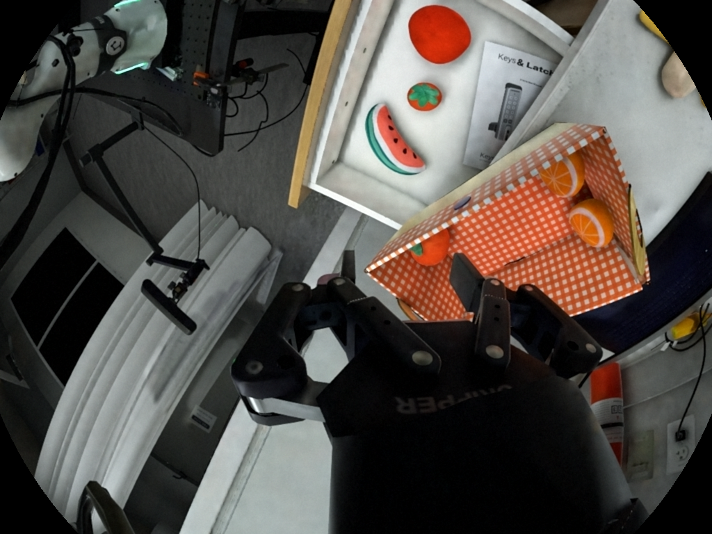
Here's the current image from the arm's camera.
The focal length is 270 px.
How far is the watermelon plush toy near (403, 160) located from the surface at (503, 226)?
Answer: About 18.7 cm.
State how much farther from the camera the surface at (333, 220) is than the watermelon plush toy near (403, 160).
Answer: About 124.0 cm.
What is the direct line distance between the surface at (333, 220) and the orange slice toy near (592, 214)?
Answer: About 151.3 cm.
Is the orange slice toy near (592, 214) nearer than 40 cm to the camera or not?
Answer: Yep.
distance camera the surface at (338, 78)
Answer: About 28.3 cm.
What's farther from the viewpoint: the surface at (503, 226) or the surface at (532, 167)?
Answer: The surface at (503, 226).
